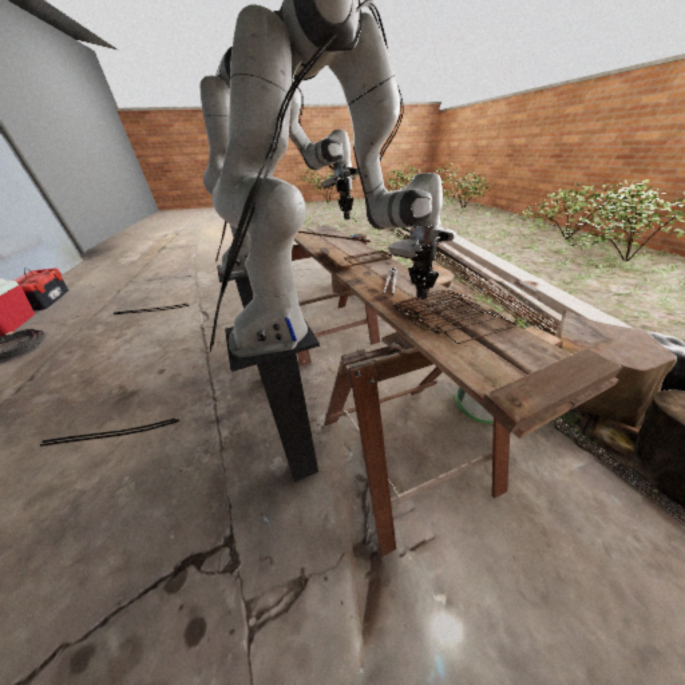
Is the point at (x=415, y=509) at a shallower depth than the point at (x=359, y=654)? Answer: No
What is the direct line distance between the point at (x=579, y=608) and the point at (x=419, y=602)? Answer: Taking depth into account, the point at (x=579, y=608) and the point at (x=419, y=602) are 51.1 cm apart.
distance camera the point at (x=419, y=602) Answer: The point at (x=419, y=602) is at a depth of 84.5 cm.
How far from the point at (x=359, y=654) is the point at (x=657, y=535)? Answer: Straight-line distance, the point at (x=657, y=535) to the point at (x=359, y=654): 118.1 cm.
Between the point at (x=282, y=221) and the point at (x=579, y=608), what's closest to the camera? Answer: Comparing the point at (x=282, y=221) with the point at (x=579, y=608), the nearer to the camera is the point at (x=282, y=221).
